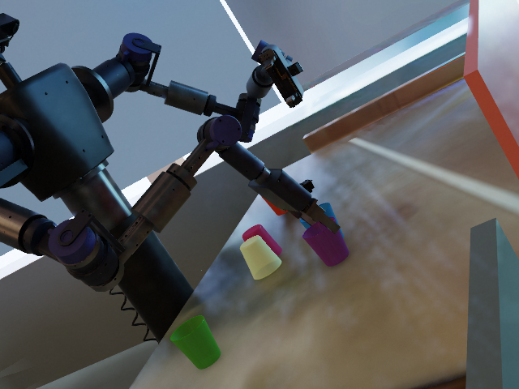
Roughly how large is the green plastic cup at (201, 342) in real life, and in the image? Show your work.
Real size ~ 10.7 cm
Opposite edges: (182, 323), (217, 359)
Apparent size = sqrt((217 - 182)**2 + (359 - 323)**2) = 50 px
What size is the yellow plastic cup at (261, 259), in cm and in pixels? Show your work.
Real size ~ 10.2 cm
Opposite edges: (251, 237), (269, 274)
Apparent size = sqrt((269 - 251)**2 + (274 - 237)**2) = 41 px
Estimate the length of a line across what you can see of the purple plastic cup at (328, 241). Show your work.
Real size ~ 6.8 cm
Opposite edges: (316, 252), (340, 231)
Apparent size = sqrt((340 - 316)**2 + (252 - 231)**2) = 32 px
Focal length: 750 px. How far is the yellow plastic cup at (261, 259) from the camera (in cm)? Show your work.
Distance from the camera = focal length * real size / apparent size = 750 * 10.2 / 41 = 186.6 cm
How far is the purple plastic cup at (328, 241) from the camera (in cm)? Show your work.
Distance from the camera = focal length * real size / apparent size = 750 * 6.8 / 32 = 159.4 cm
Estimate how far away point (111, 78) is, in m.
2.118
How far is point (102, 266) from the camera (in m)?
1.303
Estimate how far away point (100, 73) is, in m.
2.106
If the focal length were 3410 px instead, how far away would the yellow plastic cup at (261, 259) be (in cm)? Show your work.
Distance from the camera = focal length * real size / apparent size = 3410 * 10.2 / 41 = 848.3 cm
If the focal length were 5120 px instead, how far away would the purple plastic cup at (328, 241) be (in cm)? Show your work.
Distance from the camera = focal length * real size / apparent size = 5120 * 6.8 / 32 = 1088.0 cm
